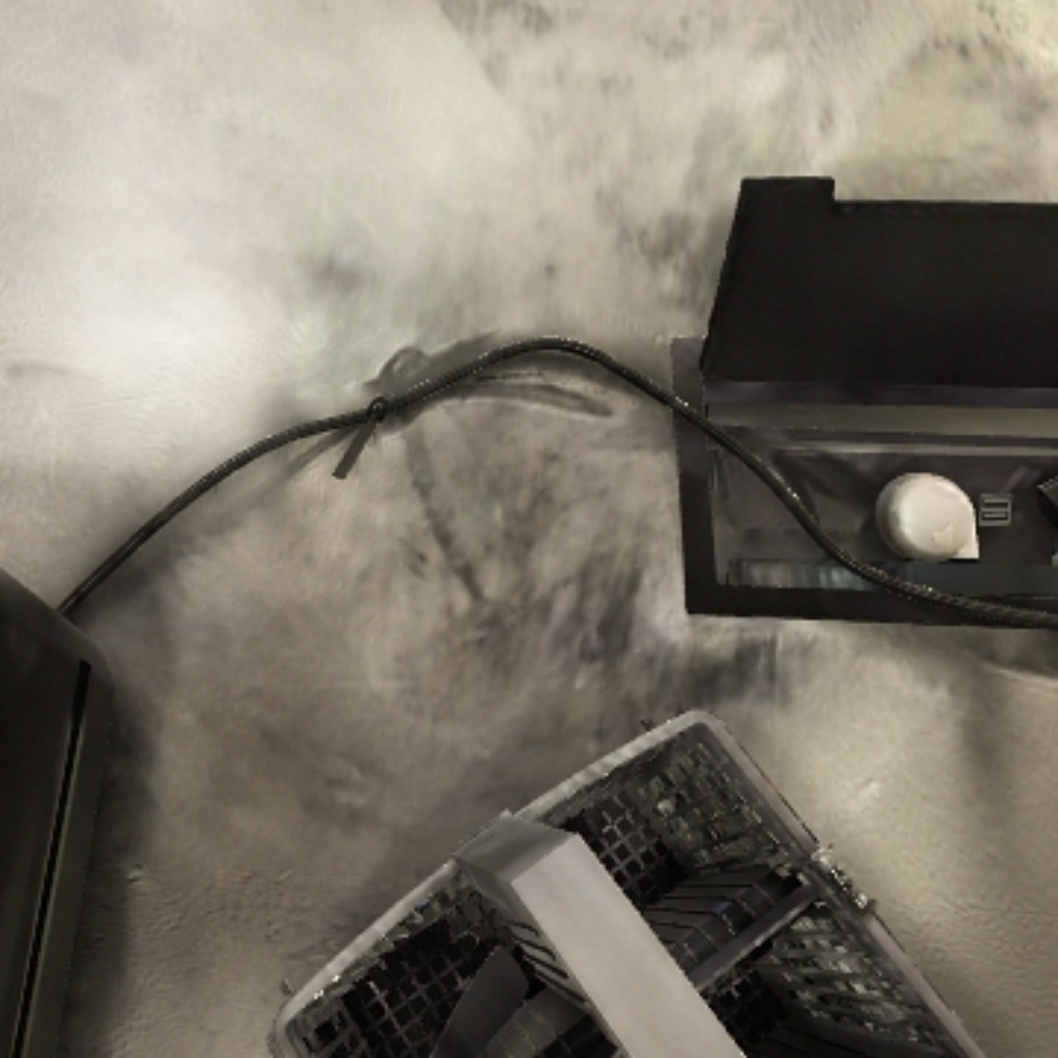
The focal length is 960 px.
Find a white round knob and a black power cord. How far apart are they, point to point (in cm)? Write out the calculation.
White round knob: at (933, 512), depth ≈ 42.7 cm
Black power cord: at (865, 571), depth ≈ 39.7 cm
Difference in the image plane ≈ 5.1 cm
Depth difference = 42.7 - 39.7 = 3.0 cm
Straight-line distance = √(difference in the image plane² + depth difference²) = √(5.1² + 3.0²) = 5.9 cm
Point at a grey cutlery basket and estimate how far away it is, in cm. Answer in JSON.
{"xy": [695, 930], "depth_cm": 28.5}
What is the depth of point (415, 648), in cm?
40.8
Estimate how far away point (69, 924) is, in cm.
35.0
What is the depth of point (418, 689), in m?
0.401
